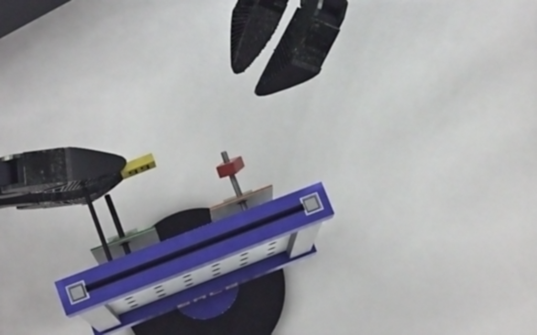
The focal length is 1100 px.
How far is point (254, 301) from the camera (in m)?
1.005
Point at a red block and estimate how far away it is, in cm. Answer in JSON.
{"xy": [233, 167], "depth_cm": 88.9}
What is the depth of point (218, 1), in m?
1.086
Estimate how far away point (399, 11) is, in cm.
108.9
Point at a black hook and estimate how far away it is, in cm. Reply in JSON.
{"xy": [95, 215], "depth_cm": 85.8}
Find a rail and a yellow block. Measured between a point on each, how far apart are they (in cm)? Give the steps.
Rail: at (163, 254), depth ≈ 79.1 cm
Yellow block: at (134, 165), depth ≈ 86.6 cm
Difference in the image plane ≈ 7.1 cm
Depth difference = 86.6 - 79.1 = 7.5 cm
Straight-line distance = sqrt(difference in the image plane^2 + depth difference^2) = sqrt(7.1^2 + 7.5^2) = 10.3 cm
